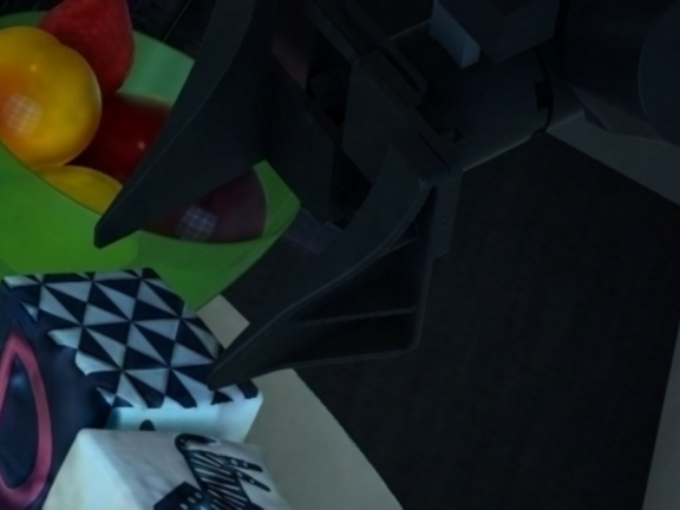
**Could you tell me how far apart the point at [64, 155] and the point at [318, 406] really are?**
Approximately 17 cm.

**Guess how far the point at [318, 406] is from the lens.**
The camera is 140 cm from the point at [318, 406].

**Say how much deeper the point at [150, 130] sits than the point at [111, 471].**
20 cm more distance.

